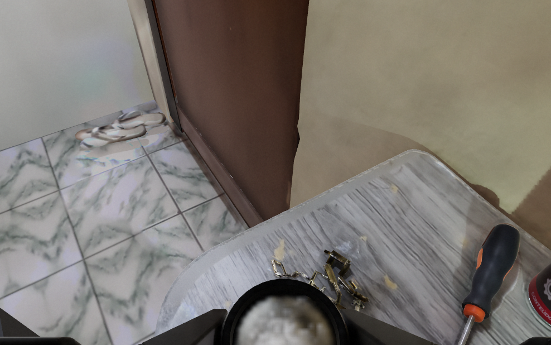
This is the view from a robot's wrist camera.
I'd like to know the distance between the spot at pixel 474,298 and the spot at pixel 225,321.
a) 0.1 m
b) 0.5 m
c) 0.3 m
c

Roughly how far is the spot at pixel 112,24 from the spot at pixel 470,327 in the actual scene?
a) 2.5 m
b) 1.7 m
b

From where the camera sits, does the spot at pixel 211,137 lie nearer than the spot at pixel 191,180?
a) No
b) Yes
b

